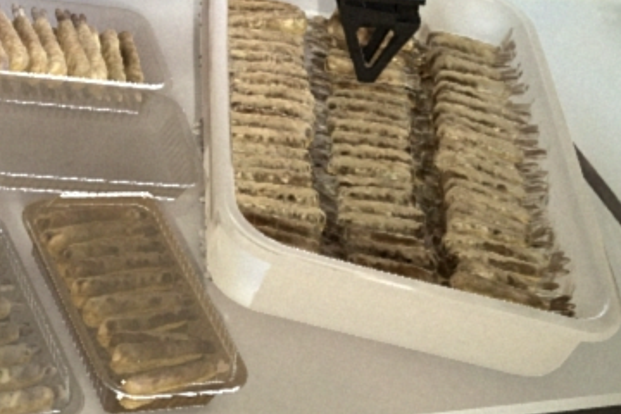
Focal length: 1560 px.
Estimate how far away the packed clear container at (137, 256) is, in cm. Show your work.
Physical span ≈ 16.4 cm
Edges: (85, 195), (183, 408)
Span in pixels = √((183 - 85)² + (408 - 195)²) = 234 px
Depth = focal length × physical span / span in pixels = 1560 × 16.4 / 234 = 109.3 cm
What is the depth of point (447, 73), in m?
1.391
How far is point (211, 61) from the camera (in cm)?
124.0
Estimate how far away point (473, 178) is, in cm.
127.8
